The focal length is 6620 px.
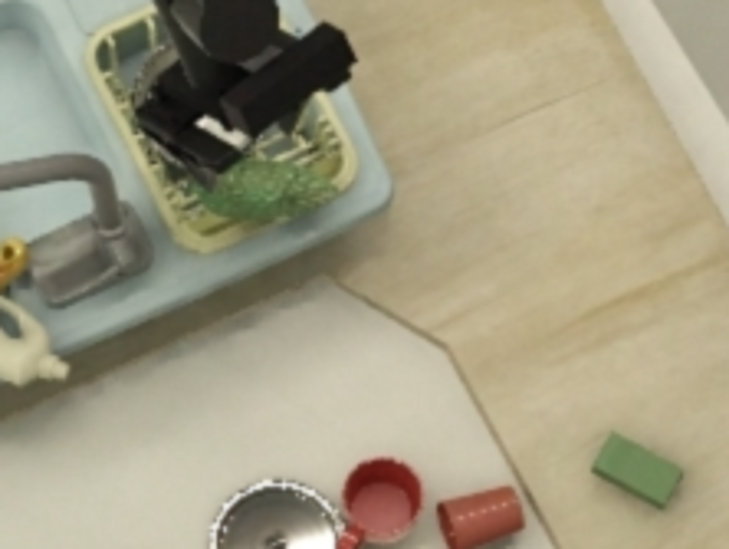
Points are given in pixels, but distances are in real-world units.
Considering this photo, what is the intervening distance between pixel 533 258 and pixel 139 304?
29.9cm

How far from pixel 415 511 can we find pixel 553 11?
1.272 ft

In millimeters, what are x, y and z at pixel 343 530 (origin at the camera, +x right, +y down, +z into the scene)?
(-15, 180, 4650)

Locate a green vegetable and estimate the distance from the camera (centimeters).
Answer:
(244, 192), 457.8 centimeters

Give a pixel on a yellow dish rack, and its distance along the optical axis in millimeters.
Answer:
(208, 235), 4656 millimeters

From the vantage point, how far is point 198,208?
4.660 m

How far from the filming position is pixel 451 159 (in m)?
4.731

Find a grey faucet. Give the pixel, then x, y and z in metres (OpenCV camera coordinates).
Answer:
[96, 264], at (-0.186, -0.007, 4.589)

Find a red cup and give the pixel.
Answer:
(481,514)

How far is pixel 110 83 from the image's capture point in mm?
4661

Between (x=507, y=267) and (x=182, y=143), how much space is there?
389mm

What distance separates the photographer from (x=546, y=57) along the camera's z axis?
4.758 meters

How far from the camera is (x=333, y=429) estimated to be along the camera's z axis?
467.8 cm

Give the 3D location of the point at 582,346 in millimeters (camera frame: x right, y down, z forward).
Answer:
(155, 51, 4691)

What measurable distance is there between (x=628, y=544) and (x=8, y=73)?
1.817 feet

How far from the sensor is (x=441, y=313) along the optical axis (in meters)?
4.695

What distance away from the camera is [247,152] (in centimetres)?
468.7

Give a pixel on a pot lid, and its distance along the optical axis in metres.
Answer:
(254, 534), 4.649 metres

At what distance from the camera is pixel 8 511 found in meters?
4.652
